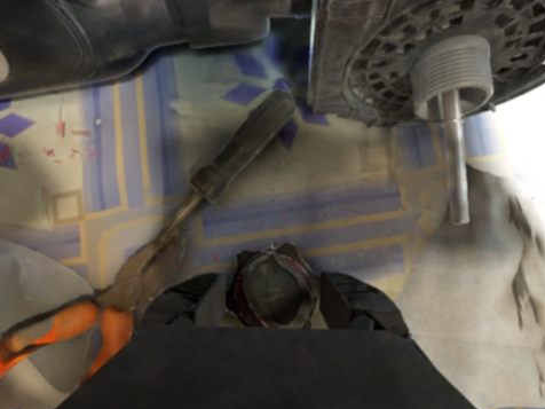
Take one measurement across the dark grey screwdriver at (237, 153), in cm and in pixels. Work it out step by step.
Actual size: about 13.4 cm
Opposite edges: (158, 238), (291, 96)
Apparent size = sqrt((291 - 158)^2 + (238 - 96)^2) = 195 px
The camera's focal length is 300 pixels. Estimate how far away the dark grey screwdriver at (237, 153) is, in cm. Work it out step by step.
Depth = focal length * actual size / apparent size = 300 * 13.4 / 195 = 20.6 cm
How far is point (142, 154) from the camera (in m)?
0.222
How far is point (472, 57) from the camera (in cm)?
13.9
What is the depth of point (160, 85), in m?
0.229
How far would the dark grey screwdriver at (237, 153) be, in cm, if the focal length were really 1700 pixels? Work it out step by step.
Depth = focal length * actual size / apparent size = 1700 * 13.4 / 195 = 116.8 cm
